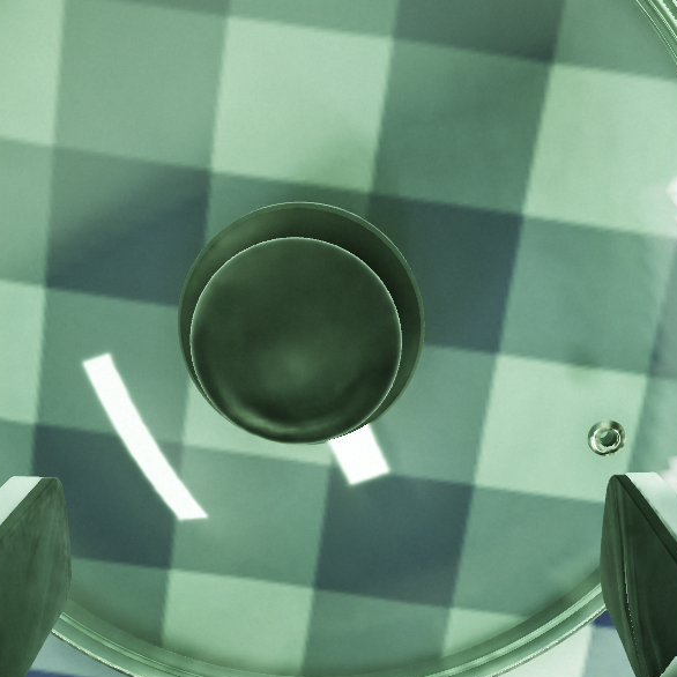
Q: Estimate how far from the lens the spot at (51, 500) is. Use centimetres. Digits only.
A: 12.8
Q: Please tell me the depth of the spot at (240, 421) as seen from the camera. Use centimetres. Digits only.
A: 19.3
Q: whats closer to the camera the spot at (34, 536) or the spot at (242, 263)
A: spot at (34, 536)
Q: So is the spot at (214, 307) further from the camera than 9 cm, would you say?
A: Yep.
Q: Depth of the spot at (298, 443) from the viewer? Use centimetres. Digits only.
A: 19.5
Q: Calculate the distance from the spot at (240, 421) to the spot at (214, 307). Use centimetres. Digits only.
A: 2.7
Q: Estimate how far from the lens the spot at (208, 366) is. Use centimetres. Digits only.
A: 18.9
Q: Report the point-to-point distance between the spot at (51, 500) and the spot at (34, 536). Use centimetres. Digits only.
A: 0.8
